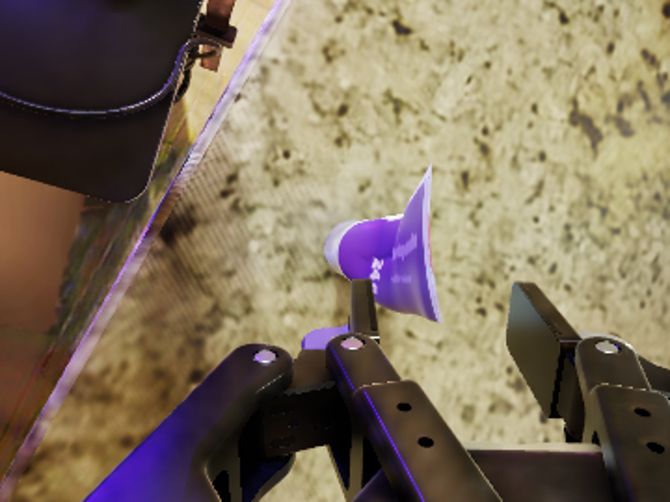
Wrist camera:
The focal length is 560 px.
Operator: How far away does the point at x=274, y=277 sit from the point where this was shot?
A) 580 millimetres
B) 151 millimetres
C) 77 millimetres
D) 296 millimetres
Robot: D
Operator: What's the camera's distance to the point at x=650, y=246?
A) 359 millimetres
B) 202 millimetres
Robot: A
Operator: Let me check the distance from the point at x=592, y=488 to the point at x=499, y=203.
A) 173 millimetres
B) 255 millimetres
Robot: B
Operator: Verify: the point at x=408, y=235 has smaller depth from the camera than the point at x=497, y=231.
A) No
B) Yes
Robot: B
Operator: Give me the range from the camera to the point at x=499, y=203.
A) 641 millimetres
B) 327 millimetres
C) 1254 millimetres
Robot: B
Operator: Out of the point at x=592, y=488 and the point at x=367, y=348, which one is the farther away?
A) the point at x=592, y=488
B) the point at x=367, y=348
Robot: B
